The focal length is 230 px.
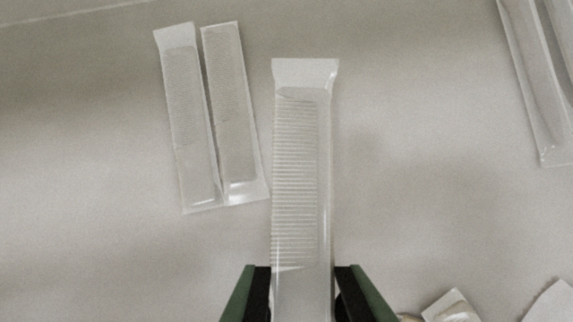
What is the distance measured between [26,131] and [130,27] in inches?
4.88

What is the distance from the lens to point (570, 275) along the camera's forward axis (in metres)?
0.176

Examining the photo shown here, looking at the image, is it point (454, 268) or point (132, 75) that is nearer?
point (454, 268)

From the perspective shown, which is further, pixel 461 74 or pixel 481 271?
pixel 461 74

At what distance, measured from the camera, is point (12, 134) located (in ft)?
0.637

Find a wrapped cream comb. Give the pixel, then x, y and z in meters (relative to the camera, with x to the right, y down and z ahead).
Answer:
(313, 237), at (0.012, 0.035, 0.106)

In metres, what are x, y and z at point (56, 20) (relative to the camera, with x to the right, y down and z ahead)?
(-0.207, -0.127, 0.210)

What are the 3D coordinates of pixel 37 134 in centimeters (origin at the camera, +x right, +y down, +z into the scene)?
(-20.8, -2.2, 19.4)

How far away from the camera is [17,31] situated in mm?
208

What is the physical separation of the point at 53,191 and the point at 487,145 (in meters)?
0.355

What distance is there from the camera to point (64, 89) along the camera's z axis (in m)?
0.200

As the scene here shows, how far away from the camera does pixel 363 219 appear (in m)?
0.183

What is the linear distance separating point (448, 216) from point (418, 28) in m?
0.164

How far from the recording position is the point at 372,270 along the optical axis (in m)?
0.177

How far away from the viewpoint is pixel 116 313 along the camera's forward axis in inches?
6.82

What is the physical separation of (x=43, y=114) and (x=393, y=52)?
0.305 metres

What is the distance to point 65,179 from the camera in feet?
0.618

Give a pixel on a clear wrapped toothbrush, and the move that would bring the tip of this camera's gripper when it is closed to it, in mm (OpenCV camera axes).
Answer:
[550, 105], offset (202, -102, 78)
